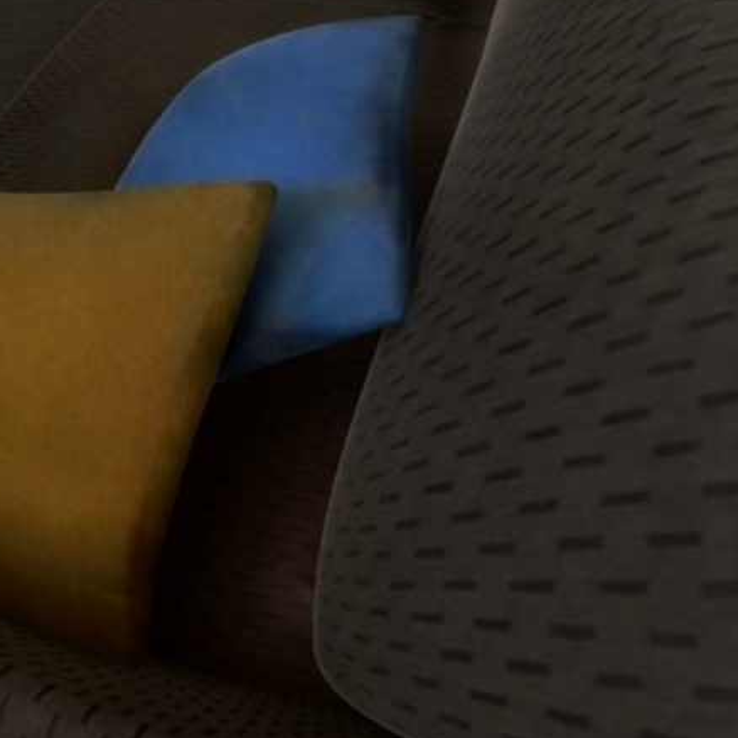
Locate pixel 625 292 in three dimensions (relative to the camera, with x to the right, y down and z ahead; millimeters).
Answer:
(60, -18, 124)

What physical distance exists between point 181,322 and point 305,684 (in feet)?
0.684

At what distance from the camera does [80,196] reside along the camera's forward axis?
0.795 feet

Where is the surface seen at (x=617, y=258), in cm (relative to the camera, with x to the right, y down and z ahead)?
(6.1, -2.7, 13.0)

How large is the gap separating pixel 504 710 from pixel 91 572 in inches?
7.91

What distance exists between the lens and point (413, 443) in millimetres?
175

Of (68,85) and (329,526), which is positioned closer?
(329,526)

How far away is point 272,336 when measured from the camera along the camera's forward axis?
240mm

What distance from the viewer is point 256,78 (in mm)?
334

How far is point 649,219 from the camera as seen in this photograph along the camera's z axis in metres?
0.123

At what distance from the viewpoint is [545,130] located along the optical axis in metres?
0.183

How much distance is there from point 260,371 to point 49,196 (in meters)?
0.172

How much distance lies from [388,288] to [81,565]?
7.36 inches

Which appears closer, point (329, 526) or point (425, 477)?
point (425, 477)

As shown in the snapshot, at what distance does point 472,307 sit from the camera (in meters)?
0.179

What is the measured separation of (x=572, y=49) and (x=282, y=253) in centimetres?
14.9

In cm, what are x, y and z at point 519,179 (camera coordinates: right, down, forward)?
(5.1, -6.6, 18.6)

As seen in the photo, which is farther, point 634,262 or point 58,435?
point 58,435

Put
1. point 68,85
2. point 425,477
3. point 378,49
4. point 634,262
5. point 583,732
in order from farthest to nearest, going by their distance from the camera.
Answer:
1. point 68,85
2. point 378,49
3. point 425,477
4. point 634,262
5. point 583,732

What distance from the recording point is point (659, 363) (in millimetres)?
109

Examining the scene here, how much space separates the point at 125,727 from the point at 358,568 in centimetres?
9.3

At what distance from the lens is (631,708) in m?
0.084

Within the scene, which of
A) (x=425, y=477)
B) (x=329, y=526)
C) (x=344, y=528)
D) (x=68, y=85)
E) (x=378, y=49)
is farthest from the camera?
(x=68, y=85)
